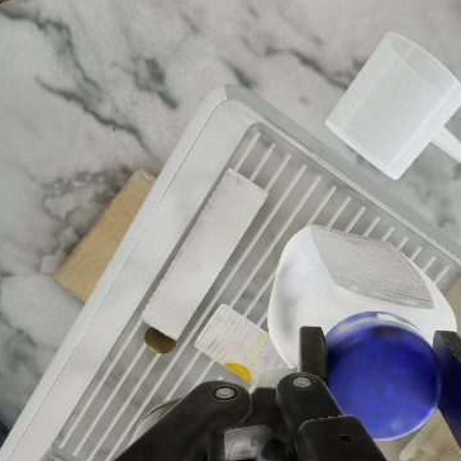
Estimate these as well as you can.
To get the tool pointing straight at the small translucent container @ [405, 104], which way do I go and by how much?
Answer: Right by 21 millimeters / up by 79 millimeters.
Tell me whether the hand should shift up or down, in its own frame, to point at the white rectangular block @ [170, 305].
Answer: Down.
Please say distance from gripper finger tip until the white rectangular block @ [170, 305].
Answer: About 140 millimeters.
